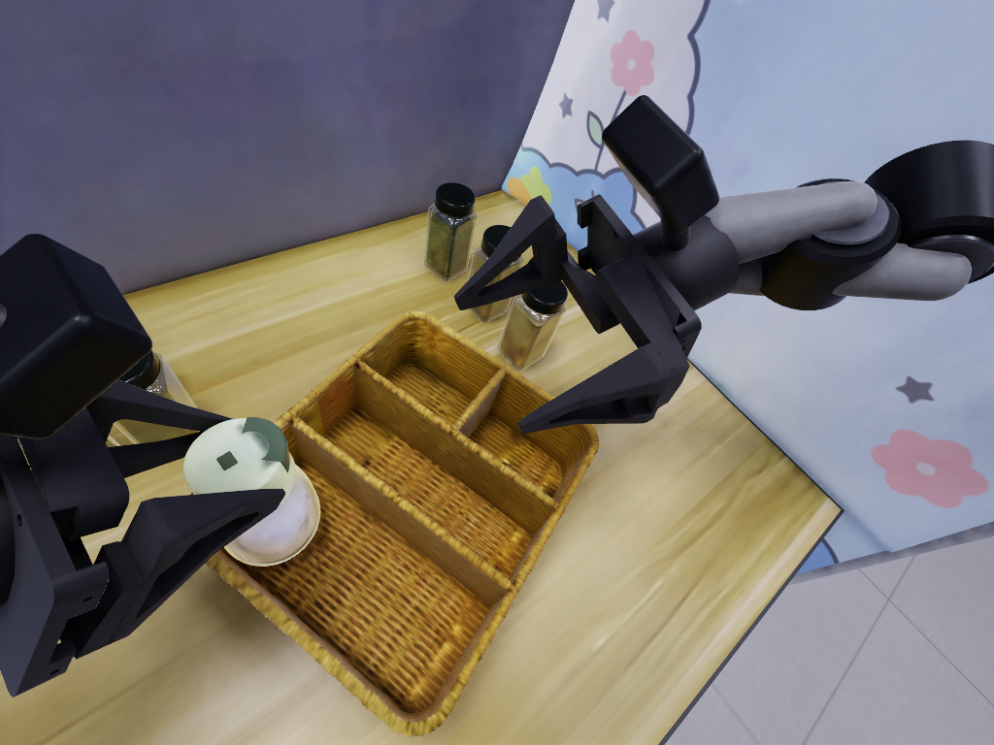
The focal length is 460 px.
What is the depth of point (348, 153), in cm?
49.8
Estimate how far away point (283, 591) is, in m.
0.34
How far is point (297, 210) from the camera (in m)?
0.51
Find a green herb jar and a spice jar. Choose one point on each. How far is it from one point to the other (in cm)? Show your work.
Green herb jar: at (448, 265), depth ≈ 53.3 cm
Spice jar: at (537, 328), depth ≈ 44.2 cm
Offset in the image plane ≈ 12.6 cm
Depth offset = 53.3 - 44.2 = 9.1 cm
Total distance = √(offset in the image plane² + depth offset²) = √(12.6² + 9.1²) = 15.5 cm
